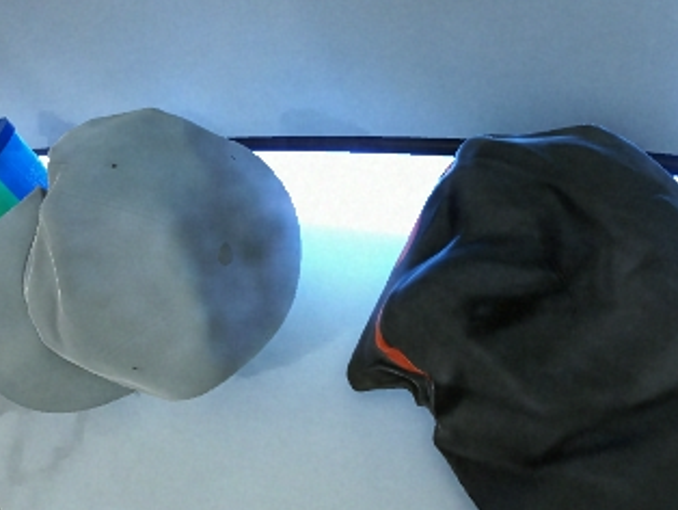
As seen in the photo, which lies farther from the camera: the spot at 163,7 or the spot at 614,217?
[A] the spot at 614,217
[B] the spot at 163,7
B

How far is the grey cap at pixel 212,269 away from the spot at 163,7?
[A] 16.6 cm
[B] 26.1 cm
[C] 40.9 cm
B

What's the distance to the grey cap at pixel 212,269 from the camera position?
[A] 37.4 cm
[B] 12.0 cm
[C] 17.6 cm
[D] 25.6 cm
D

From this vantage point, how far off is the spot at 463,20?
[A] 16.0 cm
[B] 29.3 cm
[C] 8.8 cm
B

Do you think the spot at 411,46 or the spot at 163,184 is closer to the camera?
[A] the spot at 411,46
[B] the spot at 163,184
B

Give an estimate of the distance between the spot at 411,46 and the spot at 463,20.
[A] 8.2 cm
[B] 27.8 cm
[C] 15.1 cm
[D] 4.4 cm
D

